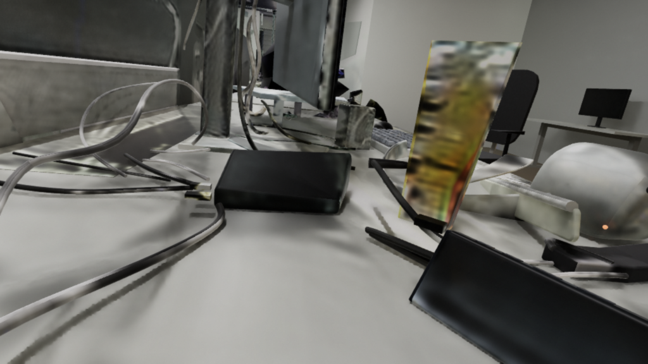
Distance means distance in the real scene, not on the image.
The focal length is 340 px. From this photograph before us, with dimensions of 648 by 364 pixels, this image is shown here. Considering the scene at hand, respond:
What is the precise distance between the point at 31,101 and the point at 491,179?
0.650 m

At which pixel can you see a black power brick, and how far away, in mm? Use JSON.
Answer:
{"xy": [327, 179], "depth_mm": 346}

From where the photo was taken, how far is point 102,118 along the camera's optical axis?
0.656 m

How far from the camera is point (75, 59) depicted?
20.71 inches

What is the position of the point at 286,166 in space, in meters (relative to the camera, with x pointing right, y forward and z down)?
(-0.040, 0.355, -0.016)

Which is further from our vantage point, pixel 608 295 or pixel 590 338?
pixel 608 295

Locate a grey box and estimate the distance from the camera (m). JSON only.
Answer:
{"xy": [358, 129], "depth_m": 0.685}

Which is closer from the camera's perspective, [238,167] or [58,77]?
[238,167]

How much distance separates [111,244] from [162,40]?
2.918 ft

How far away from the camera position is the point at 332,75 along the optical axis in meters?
0.367

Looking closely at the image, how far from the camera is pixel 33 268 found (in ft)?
0.638

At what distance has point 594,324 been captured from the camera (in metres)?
0.141

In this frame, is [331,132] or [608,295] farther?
[331,132]

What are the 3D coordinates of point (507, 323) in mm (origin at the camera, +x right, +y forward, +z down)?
(88, 162, 68)

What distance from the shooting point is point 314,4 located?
0.414 m

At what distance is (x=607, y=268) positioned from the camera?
9.96 inches

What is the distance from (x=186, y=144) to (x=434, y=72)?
0.383 m

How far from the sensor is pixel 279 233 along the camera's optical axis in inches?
10.83
